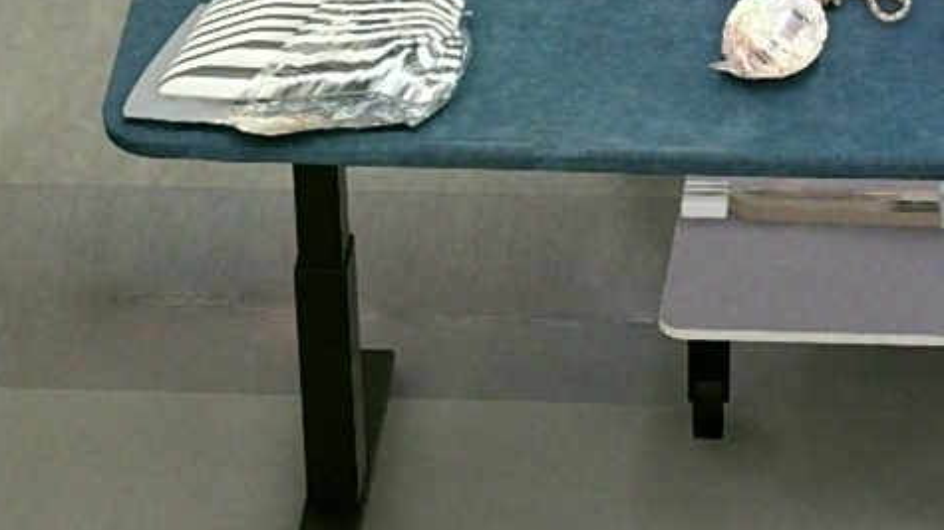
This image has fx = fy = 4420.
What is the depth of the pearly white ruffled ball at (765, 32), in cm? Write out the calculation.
Real size ≈ 9.8 cm
Edges: (727, 18), (818, 53)
Size in pixels = √((818 − 727)² + (53 − 18)²) = 97 px
Distance = focal length × real size ÷ size in pixels = 4420 × 9.8 ÷ 97 = 446.6 cm
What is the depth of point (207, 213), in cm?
566.1
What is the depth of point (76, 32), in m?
6.040
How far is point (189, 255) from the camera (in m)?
5.585
